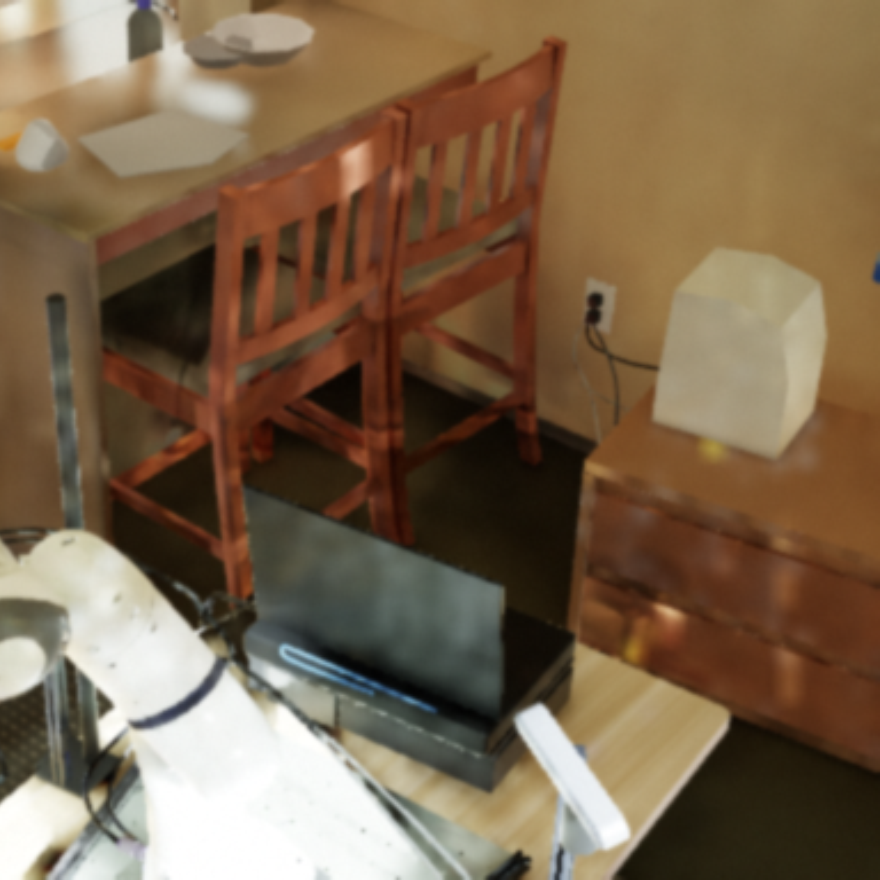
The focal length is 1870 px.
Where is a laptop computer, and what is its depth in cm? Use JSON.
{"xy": [411, 626], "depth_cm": 232.8}
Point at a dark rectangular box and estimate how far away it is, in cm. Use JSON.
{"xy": [388, 729], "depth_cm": 243.3}
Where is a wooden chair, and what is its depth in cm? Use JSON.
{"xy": [179, 335], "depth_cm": 359.2}
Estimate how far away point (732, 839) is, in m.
3.33
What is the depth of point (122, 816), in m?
2.35
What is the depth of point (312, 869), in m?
2.23
